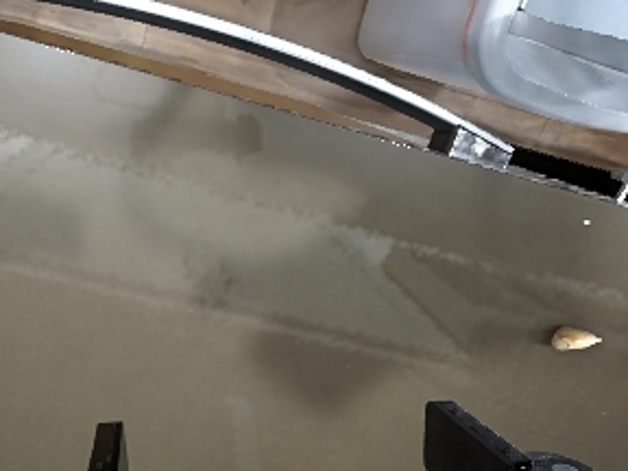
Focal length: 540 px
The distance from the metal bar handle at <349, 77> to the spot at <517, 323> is 22 cm.
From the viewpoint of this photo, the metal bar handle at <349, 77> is 46 cm away.
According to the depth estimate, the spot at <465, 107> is 137 cm from the camera.
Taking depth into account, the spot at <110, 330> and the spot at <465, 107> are 116 cm apart.
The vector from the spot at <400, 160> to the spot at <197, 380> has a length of 21 cm.
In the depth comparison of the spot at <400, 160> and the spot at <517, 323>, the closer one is the spot at <400, 160>.
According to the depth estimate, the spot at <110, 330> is 36 cm from the camera.
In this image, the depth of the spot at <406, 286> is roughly 41 cm.
